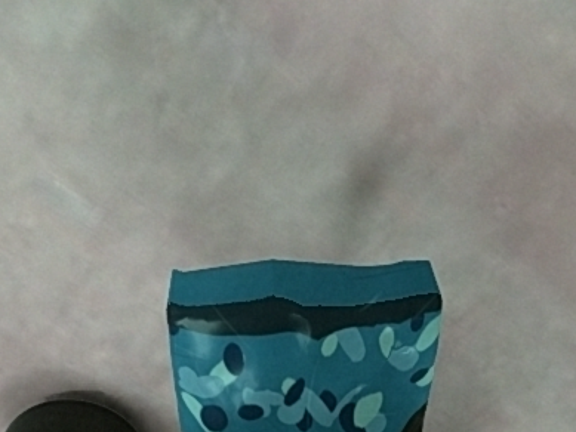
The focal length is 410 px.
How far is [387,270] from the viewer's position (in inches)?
5.05

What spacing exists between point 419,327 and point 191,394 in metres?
0.07

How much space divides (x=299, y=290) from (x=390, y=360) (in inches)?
1.40

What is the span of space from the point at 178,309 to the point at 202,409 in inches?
1.33

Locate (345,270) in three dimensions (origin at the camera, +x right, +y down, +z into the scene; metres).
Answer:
(0.019, 0.019, 0.129)

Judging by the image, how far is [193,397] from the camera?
12.8 centimetres

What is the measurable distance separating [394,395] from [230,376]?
5.1 centimetres

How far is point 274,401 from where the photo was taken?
0.391ft

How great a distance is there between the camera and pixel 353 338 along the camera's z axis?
120 mm

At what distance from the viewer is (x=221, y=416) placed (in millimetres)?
124

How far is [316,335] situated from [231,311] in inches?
1.04

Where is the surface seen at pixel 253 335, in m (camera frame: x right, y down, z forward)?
(-0.010, 0.038, 0.121)

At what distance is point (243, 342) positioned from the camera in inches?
4.78

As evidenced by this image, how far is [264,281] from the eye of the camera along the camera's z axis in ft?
0.41

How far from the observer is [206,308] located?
12.3 centimetres

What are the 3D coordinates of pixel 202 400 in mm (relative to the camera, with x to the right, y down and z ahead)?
(-27, 61, 127)

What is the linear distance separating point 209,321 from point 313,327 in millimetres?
32

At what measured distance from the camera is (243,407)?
12.1cm
